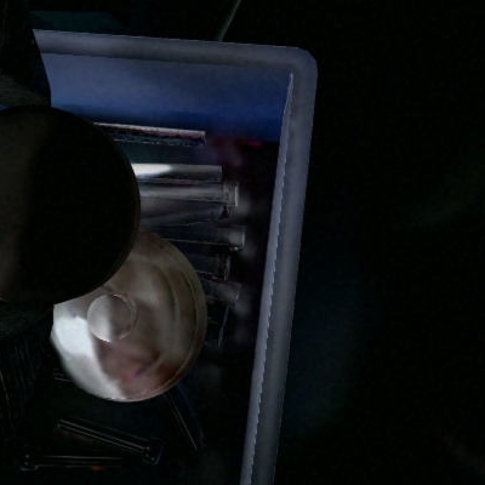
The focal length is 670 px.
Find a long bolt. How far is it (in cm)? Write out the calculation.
Position in the image: (72, 426)
Endpoints: (58, 425), (161, 452)
Span in pixels = √((161 - 58)² + (452 - 425)²) = 106 px
True span ≈ 4.9 cm
Distance from the camera = focal length · true span / span in pixels = 670 · 4.9 / 106 = 31.0 cm
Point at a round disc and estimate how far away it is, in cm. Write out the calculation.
Position in the image: (53, 212)
Endpoints: (38, 105), (38, 306)
Span in pixels = 306 - 105 = 201 px
True span ≈ 5.5 cm
Distance from the camera = focal length · true span / span in pixels = 670 · 5.5 / 201 = 18.3 cm
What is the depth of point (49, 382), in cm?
30.5
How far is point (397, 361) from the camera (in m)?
0.30
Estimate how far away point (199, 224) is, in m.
0.30
